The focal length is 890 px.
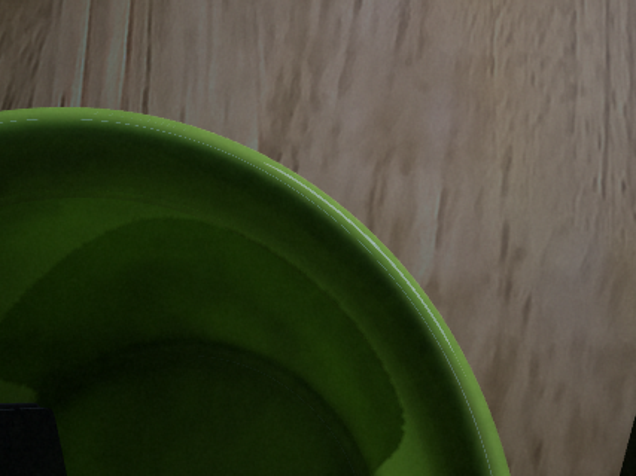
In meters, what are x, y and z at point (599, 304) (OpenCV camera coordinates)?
(0.056, 0.013, 0.179)

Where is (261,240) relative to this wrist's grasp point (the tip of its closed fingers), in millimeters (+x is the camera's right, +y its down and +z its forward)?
(-8, -20, 2)

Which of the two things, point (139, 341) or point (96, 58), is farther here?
point (96, 58)

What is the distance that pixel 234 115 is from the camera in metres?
0.191

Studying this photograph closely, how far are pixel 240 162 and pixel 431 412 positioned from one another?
29 millimetres

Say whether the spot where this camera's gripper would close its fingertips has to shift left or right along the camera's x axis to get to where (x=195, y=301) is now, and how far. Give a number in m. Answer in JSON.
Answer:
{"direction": "left", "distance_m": 0.021}

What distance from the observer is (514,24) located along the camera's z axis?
0.197 m

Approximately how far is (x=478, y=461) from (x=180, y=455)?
0.096 meters

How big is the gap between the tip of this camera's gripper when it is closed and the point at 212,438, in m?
0.079

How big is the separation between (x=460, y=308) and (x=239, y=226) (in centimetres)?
9.6

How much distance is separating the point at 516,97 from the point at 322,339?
10.1 centimetres

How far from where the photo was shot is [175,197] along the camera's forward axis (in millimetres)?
91

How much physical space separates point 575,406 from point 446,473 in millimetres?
101

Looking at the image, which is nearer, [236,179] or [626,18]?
[236,179]

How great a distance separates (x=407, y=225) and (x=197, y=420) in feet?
0.189

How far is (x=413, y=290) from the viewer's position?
8.0 centimetres

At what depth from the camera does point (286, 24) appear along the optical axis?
0.647ft

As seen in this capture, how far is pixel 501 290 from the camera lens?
180 millimetres

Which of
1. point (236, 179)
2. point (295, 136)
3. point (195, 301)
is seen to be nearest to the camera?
point (236, 179)

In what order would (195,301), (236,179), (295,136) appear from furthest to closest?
(295,136)
(195,301)
(236,179)

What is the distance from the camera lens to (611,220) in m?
0.184

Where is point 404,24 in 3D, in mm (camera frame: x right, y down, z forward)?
(19, -47, 197)

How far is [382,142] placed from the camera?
0.189 m

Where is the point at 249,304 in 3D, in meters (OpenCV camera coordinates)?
(-0.009, 0.009, 0.123)

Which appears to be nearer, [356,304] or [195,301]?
[356,304]

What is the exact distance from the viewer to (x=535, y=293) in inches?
7.06
